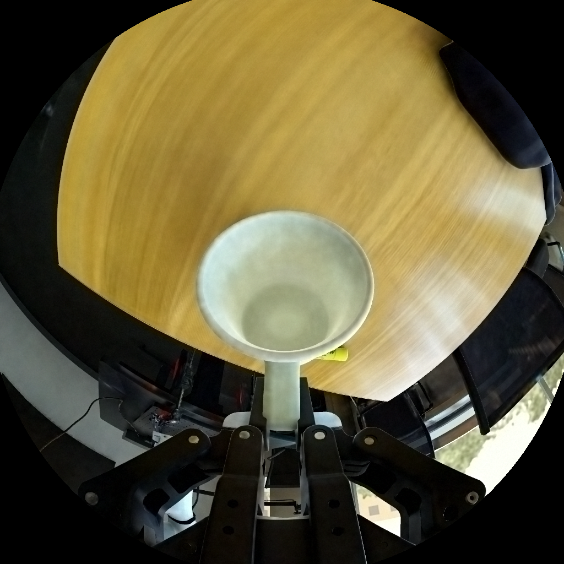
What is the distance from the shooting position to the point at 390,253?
20.2 cm

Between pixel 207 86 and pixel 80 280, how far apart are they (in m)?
0.32

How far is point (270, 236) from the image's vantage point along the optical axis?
0.14 m

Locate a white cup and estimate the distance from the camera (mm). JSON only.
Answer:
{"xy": [299, 273], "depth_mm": 170}

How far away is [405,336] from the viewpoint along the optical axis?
275mm

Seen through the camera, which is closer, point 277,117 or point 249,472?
point 249,472

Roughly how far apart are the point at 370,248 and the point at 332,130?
124 mm

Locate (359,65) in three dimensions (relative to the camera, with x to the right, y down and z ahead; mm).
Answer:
(71, -199, 100)

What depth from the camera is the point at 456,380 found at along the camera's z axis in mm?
1052

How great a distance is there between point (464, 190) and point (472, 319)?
0.866 feet

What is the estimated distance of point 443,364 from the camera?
1.23m

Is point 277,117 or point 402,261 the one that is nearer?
point 277,117

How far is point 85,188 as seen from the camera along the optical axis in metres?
0.14

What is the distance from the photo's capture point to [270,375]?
0.08 m

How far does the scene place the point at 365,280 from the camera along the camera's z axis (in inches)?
3.97

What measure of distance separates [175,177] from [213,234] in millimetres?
69

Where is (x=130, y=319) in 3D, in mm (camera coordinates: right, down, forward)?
(-1148, 285, 1227)
